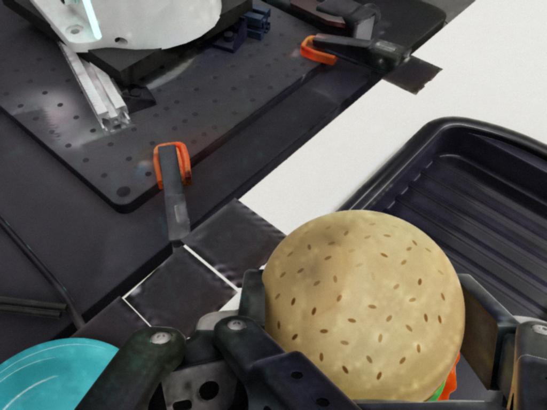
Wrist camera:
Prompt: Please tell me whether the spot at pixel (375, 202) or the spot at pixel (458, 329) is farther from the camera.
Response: the spot at pixel (375, 202)

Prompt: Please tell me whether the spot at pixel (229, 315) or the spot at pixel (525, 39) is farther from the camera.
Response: the spot at pixel (525, 39)

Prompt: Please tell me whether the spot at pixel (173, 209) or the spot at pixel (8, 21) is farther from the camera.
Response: the spot at pixel (8, 21)

